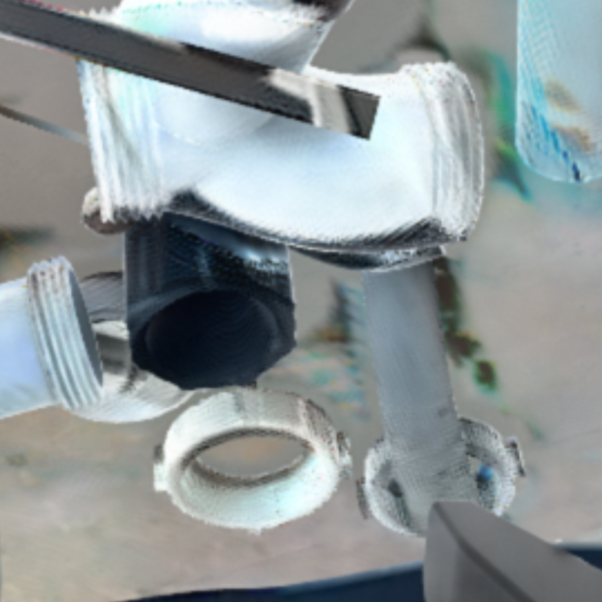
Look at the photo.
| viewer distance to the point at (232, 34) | 28.7 cm |
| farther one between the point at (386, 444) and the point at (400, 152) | the point at (386, 444) |
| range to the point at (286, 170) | 31.4 cm |
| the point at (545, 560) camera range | 12.0 cm |
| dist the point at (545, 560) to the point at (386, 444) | 33.3 cm |
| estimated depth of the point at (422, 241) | 33.5 cm |
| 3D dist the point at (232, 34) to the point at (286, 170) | 3.8 cm |
